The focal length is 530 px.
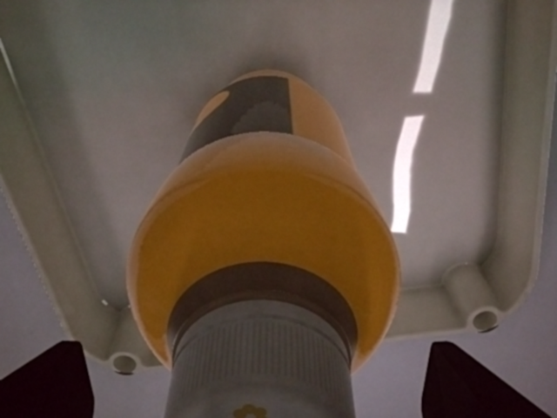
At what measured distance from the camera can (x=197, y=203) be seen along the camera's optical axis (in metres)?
0.10

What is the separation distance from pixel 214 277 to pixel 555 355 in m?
0.26

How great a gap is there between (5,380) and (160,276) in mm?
39

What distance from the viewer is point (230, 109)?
5.84 inches

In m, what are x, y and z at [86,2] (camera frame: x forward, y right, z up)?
(0.195, -0.070, 0.076)

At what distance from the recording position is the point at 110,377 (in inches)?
11.57

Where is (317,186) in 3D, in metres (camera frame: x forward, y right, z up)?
(0.101, 0.007, 0.004)

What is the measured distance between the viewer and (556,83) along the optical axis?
0.22 metres

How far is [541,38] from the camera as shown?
0.589 ft

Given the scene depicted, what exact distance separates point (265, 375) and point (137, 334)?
186 mm

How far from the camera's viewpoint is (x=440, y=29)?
0.20 m

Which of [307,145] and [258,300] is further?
[307,145]

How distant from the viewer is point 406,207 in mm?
236

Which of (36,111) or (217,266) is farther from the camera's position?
(36,111)

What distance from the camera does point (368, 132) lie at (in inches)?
8.62

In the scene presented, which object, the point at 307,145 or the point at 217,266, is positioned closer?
the point at 217,266

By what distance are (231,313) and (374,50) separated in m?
0.15
